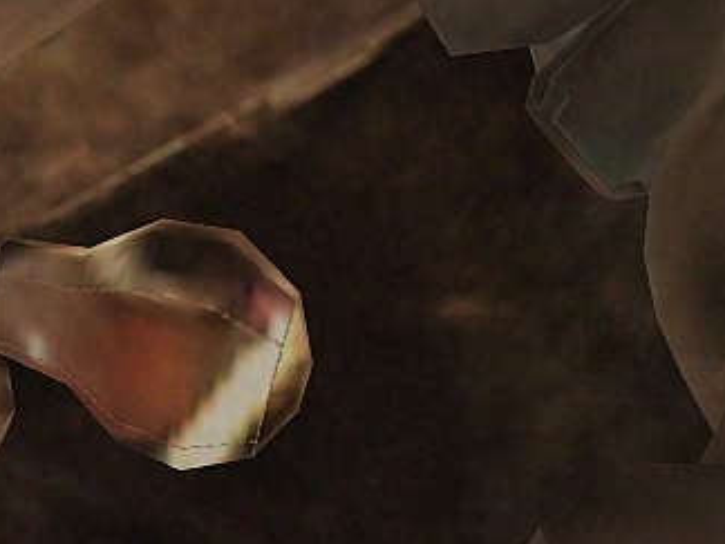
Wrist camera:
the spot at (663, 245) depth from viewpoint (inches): 2.7
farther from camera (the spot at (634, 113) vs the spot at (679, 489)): spot at (634, 113)
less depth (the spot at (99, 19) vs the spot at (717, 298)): spot at (717, 298)
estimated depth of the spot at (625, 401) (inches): 5.7
